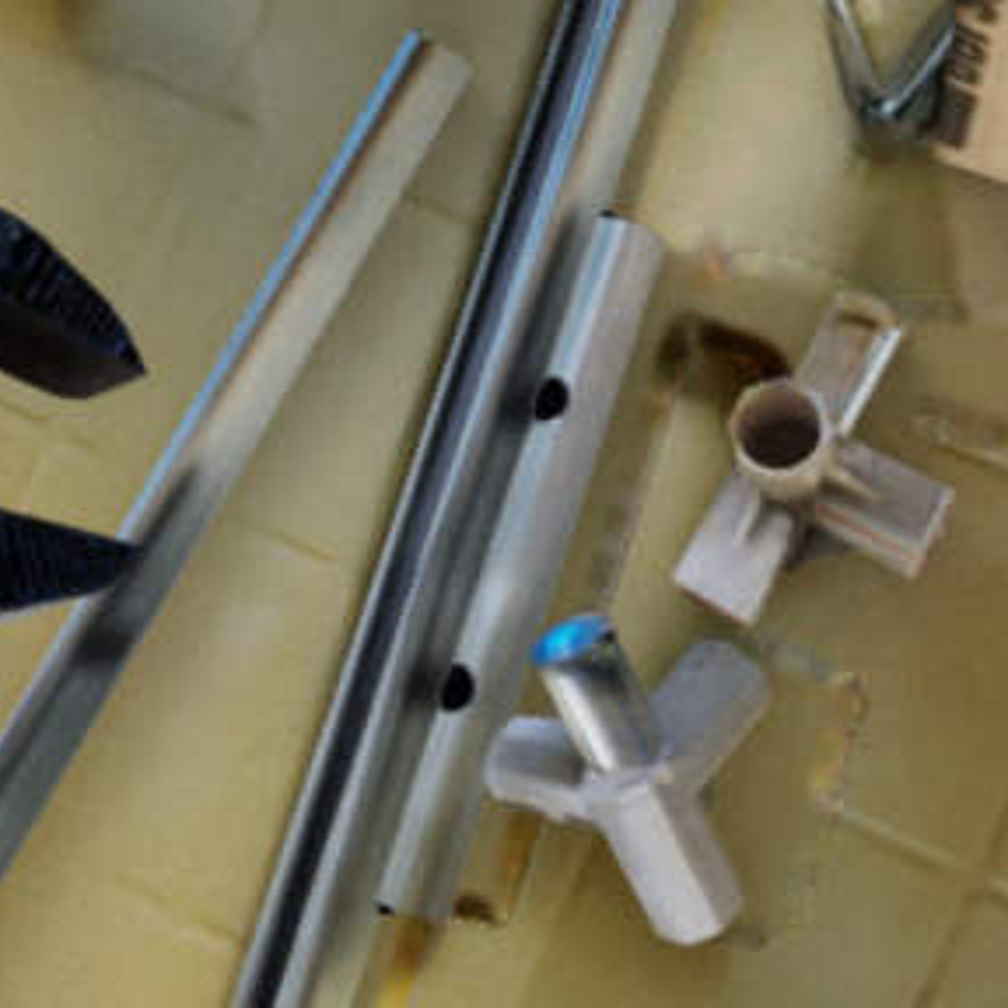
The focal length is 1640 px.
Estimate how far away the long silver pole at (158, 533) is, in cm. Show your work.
True span ≈ 2.0 cm
Endpoints: (129, 516), (192, 553)
Span in the image = √((192 - 129)² + (553 - 516)²) = 73 px
Depth = focal length × true span / span in the image = 1640 × 2.0 / 73 = 44.9 cm
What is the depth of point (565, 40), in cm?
48.6
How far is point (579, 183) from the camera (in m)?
0.468
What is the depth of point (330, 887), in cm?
45.0
